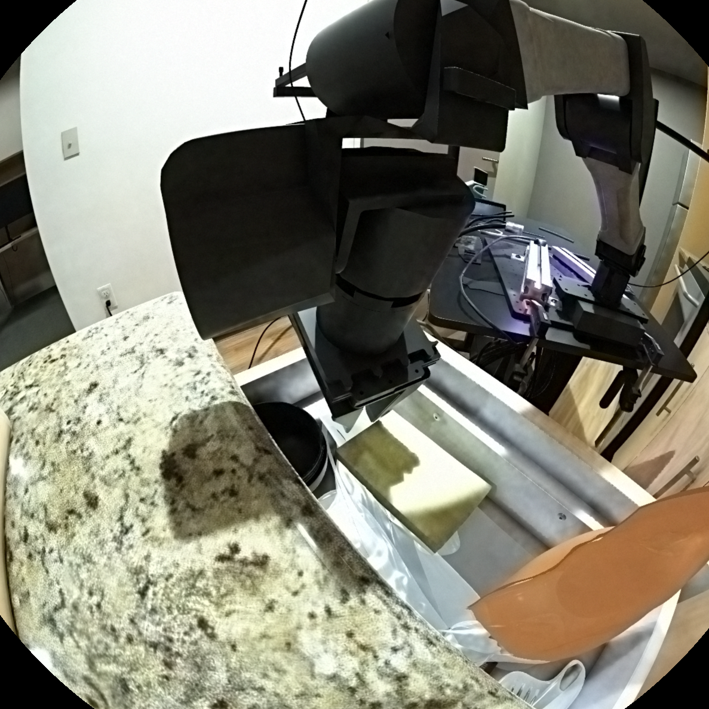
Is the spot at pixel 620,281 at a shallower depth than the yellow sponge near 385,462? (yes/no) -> no
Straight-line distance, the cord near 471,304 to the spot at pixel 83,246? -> Approximately 55.4 inches.
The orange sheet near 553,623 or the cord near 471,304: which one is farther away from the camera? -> Looks like the cord.
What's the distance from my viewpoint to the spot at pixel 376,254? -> The spot at pixel 376,254 sits about 4.6 inches away.
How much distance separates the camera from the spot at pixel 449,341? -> The spot at pixel 449,341 sits about 58.7 inches away.
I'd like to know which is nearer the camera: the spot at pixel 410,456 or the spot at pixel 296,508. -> The nearer one is the spot at pixel 296,508.
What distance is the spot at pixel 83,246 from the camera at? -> I'd estimate 34.1 inches.
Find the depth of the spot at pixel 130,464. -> About 4.4 inches from the camera.
